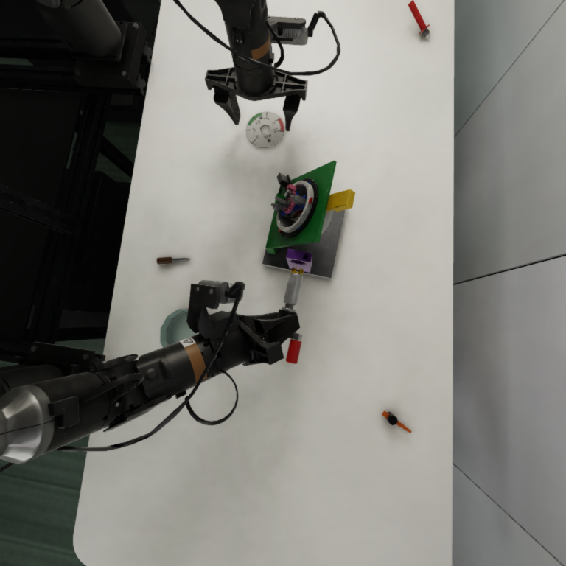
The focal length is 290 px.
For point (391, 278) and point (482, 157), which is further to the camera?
point (482, 157)

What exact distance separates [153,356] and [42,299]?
38.4 cm

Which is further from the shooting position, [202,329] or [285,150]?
[285,150]

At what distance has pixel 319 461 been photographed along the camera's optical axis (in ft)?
1.56

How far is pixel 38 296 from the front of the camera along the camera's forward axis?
546 millimetres

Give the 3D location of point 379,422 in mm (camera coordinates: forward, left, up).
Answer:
(477, -158, -229)

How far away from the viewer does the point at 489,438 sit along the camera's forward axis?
53.7cm

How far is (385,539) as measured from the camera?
45.2cm

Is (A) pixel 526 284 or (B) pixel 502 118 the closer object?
(A) pixel 526 284

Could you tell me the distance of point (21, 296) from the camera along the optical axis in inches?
21.33

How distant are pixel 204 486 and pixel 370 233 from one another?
0.52 m

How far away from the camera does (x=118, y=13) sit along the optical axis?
91.2 centimetres

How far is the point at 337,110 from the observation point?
56.3cm

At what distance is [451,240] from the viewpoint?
1.671ft

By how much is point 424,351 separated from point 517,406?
0.557 ft

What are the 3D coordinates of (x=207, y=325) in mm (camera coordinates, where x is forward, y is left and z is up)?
(343, 89, -50)

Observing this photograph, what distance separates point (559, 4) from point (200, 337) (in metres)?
0.73
